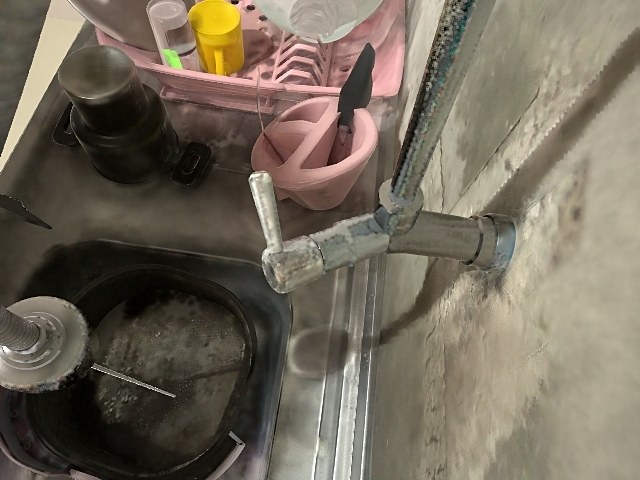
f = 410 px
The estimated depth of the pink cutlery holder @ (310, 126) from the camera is 51.3 centimeters.
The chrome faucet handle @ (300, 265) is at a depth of 19.5 centimeters.
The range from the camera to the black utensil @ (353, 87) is 50.1 centimeters.
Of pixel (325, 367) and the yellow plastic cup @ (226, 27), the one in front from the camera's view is pixel (325, 367).
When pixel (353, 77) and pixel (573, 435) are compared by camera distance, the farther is pixel (353, 77).
